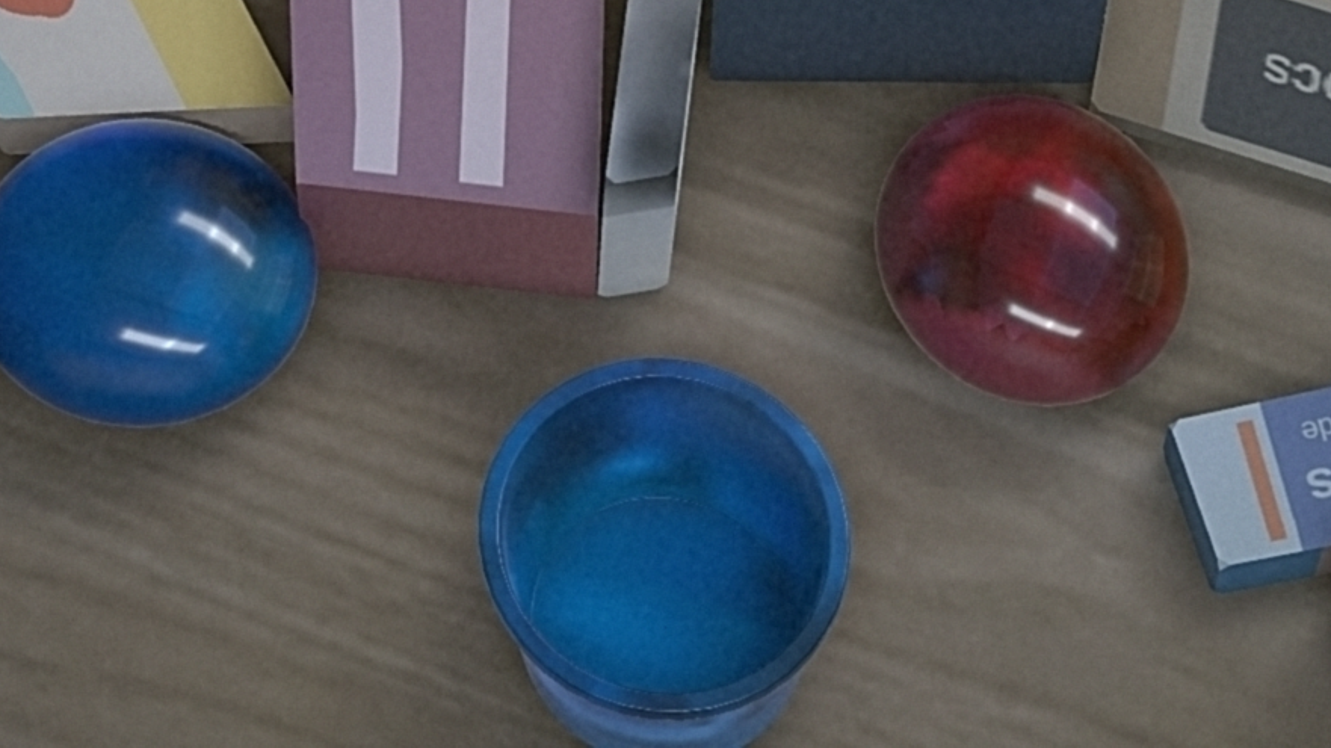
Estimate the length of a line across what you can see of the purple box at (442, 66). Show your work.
Real size ≈ 6.1 cm
Edge pixels: (291, 66), (602, 66)
Size in the image = 602 - 291 = 311 px
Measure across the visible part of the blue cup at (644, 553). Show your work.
Real size ≈ 6.9 cm
Edge pixels: (480, 553), (850, 553)
Size in the image = 850 - 480 = 370 px
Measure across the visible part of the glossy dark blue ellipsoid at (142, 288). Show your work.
Real size ≈ 6.2 cm
Edge pixels: (142, 119), (142, 427)
Size in the image = 427 - 119 = 308 px
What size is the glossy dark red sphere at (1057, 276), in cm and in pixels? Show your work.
Real size ≈ 6.5 cm
Edge pixels: (915, 133), (1147, 366)
Size in the image = sqrt((1147 - 915)^2 + (366 - 133)^2) = 329 px
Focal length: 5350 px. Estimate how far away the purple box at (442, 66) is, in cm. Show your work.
Depth = focal length * real size / size in the image = 5350 * 6.1 / 311 = 104.9 cm
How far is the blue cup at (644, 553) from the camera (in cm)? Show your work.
Depth = focal length * real size / size in the image = 5350 * 6.9 / 370 = 99.8 cm
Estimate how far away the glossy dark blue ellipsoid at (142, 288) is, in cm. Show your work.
Depth = focal length * real size / size in the image = 5350 * 6.2 / 308 = 107.7 cm
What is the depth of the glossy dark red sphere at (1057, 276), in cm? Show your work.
Depth = focal length * real size / size in the image = 5350 * 6.5 / 329 = 105.7 cm
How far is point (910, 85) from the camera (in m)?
1.089
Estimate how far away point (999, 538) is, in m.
1.044
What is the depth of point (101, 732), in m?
1.021
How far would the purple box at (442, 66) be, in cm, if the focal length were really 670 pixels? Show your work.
Depth = focal length * real size / size in the image = 670 * 6.1 / 311 = 13.1 cm
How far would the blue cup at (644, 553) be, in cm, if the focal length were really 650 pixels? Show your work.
Depth = focal length * real size / size in the image = 650 * 6.9 / 370 = 12.1 cm
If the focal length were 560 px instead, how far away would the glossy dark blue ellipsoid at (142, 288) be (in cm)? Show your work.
Depth = focal length * real size / size in the image = 560 * 6.2 / 308 = 11.3 cm
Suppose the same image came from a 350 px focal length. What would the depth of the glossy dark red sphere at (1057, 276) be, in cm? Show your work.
Depth = focal length * real size / size in the image = 350 * 6.5 / 329 = 6.9 cm
